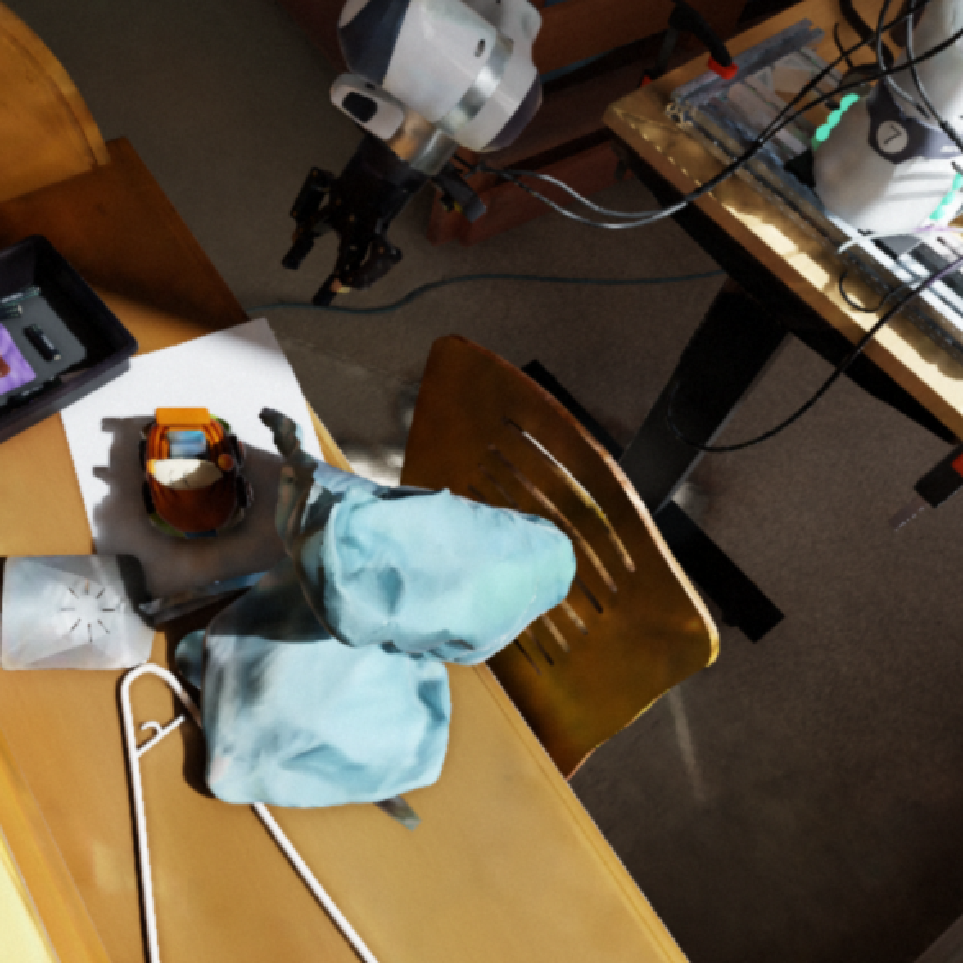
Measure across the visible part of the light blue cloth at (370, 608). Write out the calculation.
Real size ≈ 26.2 cm
Edges: (291, 807), (419, 488)
Size in the image = √((419 - 291)² + (807 - 488)²) = 344 px
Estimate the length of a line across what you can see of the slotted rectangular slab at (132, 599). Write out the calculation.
Real size ≈ 9.3 cm
Edges: (132, 555), (134, 666)
Size in the image = √((134 - 132)² + (666 - 555)²) = 111 px
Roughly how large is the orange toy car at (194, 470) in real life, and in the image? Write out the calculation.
Real size ≈ 11.5 cm
Edges: (188, 408), (201, 537)
Size in the image = √((201 - 188)² + (537 - 408)²) = 130 px
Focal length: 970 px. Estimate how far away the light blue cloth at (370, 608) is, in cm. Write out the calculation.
Distance = focal length · real size / size in the image = 970 · 26.2 / 344 = 73.9 cm
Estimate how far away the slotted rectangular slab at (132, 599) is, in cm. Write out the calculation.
Distance = focal length · real size / size in the image = 970 · 9.3 / 111 = 81.3 cm
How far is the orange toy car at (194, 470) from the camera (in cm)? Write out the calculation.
Distance = focal length · real size / size in the image = 970 · 11.5 / 130 = 85.8 cm
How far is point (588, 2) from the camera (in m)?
1.65
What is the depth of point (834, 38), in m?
1.32
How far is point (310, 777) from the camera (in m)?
0.74
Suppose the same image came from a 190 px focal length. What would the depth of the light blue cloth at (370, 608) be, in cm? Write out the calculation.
Distance = focal length · real size / size in the image = 190 · 26.2 / 344 = 14.5 cm
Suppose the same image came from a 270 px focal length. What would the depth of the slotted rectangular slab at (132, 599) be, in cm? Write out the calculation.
Distance = focal length · real size / size in the image = 270 · 9.3 / 111 = 22.6 cm
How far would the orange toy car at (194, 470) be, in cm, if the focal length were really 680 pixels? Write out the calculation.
Distance = focal length · real size / size in the image = 680 · 11.5 / 130 = 60.2 cm
